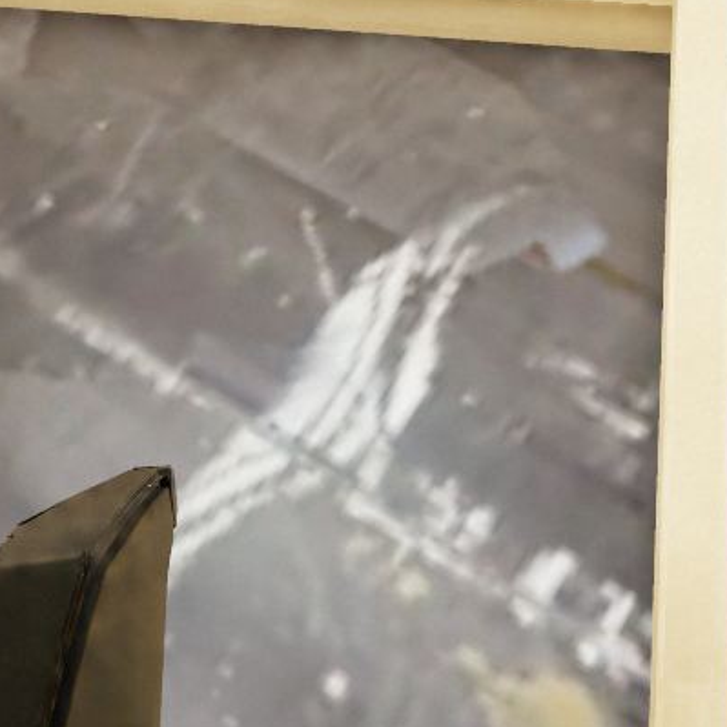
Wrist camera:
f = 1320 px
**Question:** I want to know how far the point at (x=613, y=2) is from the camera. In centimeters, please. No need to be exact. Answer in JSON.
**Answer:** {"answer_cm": 25}

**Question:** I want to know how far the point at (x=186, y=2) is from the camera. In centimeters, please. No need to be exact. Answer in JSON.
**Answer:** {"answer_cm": 27}

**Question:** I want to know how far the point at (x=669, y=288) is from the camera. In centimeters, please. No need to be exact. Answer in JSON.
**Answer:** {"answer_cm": 21}

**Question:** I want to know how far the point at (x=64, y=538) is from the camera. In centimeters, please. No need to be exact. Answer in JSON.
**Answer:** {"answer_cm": 8}

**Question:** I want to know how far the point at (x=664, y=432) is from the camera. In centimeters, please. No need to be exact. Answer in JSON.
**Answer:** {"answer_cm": 20}

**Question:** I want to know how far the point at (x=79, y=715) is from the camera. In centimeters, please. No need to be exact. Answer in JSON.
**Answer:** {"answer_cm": 7}

